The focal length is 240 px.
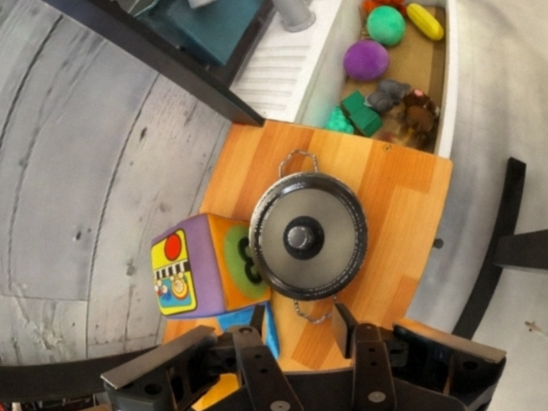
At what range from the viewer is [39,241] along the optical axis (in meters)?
0.138

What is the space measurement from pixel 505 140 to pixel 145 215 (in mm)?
976

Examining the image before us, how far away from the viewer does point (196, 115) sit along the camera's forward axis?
24.2 centimetres

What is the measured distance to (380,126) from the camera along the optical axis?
0.964ft

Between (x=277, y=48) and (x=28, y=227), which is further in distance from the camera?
(x=277, y=48)

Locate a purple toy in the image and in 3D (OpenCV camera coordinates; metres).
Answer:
[371, 53], at (0.130, -0.204, 0.266)

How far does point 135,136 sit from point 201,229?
110 millimetres

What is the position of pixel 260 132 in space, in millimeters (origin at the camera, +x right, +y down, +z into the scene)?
(-15, -82, 266)

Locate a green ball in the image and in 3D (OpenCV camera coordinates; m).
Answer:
[385,28], at (0.161, -0.255, 0.263)

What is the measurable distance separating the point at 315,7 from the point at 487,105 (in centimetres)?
75.0

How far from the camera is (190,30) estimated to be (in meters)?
0.184

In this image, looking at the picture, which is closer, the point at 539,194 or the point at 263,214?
the point at 263,214

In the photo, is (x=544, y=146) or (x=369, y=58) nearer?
(x=369, y=58)

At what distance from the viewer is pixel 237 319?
23.2 centimetres

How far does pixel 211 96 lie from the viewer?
0.715ft

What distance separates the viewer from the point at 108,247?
0.656 ft

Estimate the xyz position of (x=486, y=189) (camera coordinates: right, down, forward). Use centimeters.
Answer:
(66.1, -4.3, 55.6)

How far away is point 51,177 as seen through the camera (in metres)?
0.137

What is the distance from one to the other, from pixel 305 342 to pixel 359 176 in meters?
0.161

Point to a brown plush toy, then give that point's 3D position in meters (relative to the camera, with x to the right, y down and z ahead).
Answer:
[420,110], at (0.162, -0.105, 0.222)
